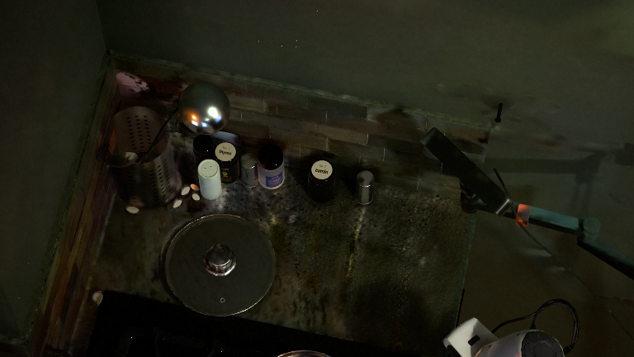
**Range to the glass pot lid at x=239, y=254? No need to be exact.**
~11 ft

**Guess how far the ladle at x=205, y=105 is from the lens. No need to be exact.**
~10 ft

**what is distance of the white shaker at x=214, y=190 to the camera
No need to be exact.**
~11 ft

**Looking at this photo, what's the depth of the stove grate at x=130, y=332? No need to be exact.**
~10 ft

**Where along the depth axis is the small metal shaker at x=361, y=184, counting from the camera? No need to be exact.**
~11 ft

